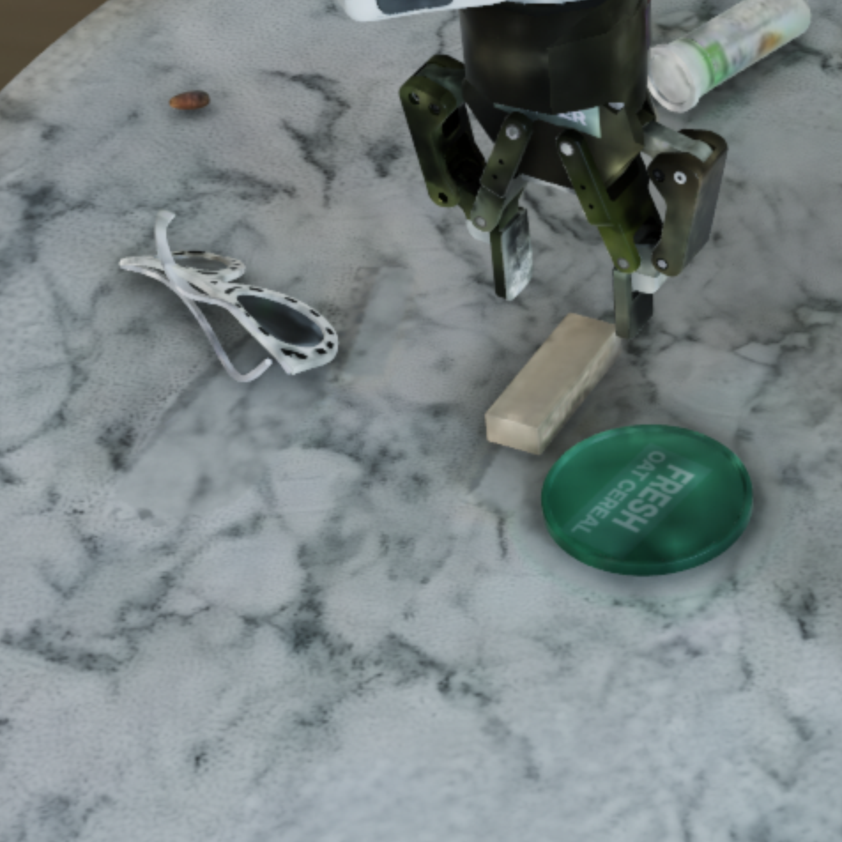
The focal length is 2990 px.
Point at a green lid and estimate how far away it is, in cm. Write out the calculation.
Pixel: (614, 485)
Edge pixels: (541, 500), (753, 500)
Span in the image = 753 - 541 = 212 px
Real span: about 8.5 cm
Depth = focal length * real span / span in the image = 2990 * 8.5 / 212 = 119.9 cm
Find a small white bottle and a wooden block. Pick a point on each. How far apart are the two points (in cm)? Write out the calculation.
Small white bottle: pixel (736, 30), depth: about 142.4 cm
Wooden block: pixel (558, 361), depth: about 125.4 cm
Offset across the image: about 17.5 cm
Depth offset = 142.4 - 125.4 = 17.0 cm
Total distance = sqrt(offset across the image^2 + depth offset^2) = sqrt(17.5^2 + 17.0^2) = 24.4 cm
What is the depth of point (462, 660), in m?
1.140
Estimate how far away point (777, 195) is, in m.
1.367
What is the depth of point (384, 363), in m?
1.283
